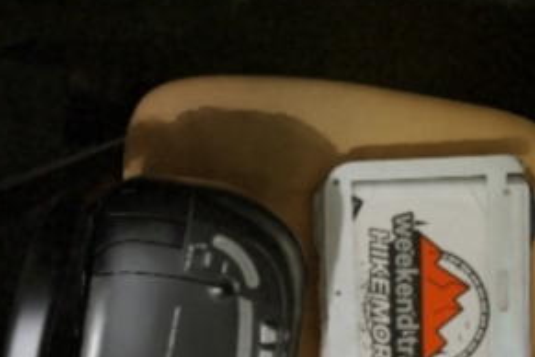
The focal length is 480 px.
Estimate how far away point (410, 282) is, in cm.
47.0
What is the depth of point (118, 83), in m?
0.95
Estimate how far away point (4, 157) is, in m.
0.97
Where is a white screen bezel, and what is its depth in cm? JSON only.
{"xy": [515, 356], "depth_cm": 46.1}
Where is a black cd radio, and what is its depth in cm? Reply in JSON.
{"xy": [212, 337], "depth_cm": 35.9}
